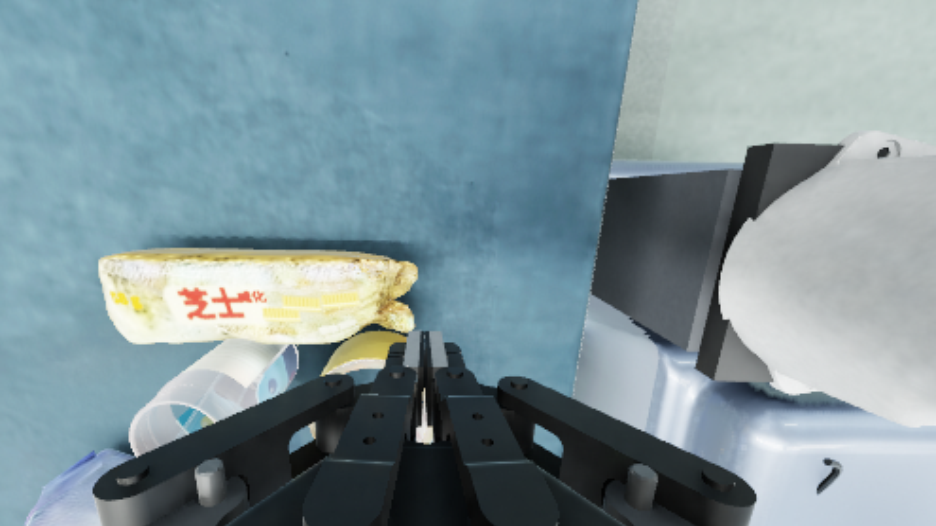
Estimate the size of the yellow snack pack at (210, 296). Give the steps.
True size ≈ 18.9 cm
Edges: (104, 296), (400, 296)
Size in pixels = 400 − 104 = 296 px
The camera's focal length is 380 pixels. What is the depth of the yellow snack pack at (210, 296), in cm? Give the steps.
Depth = focal length × true size ÷ size in pixels = 380 × 18.9 ÷ 296 = 24.3 cm
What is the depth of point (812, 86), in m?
0.926
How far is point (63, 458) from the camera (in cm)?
32.9
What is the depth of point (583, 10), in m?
0.242
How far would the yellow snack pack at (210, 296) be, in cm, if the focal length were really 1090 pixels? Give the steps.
Depth = focal length × true size ÷ size in pixels = 1090 × 18.9 ÷ 296 = 69.6 cm
